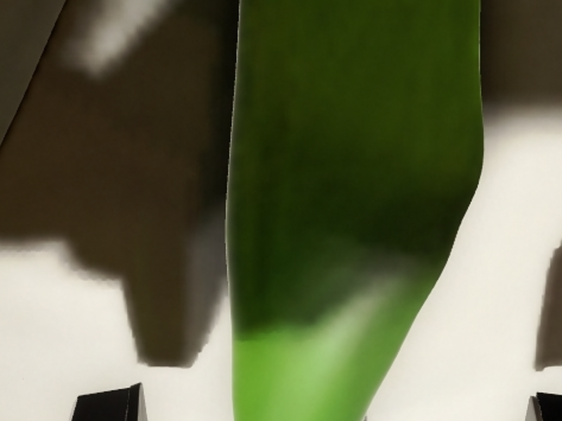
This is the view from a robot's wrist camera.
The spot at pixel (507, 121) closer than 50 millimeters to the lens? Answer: no
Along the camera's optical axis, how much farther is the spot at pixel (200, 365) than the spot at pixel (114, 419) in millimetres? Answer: 22 millimeters
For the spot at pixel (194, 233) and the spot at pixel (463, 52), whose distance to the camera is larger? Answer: the spot at pixel (194, 233)
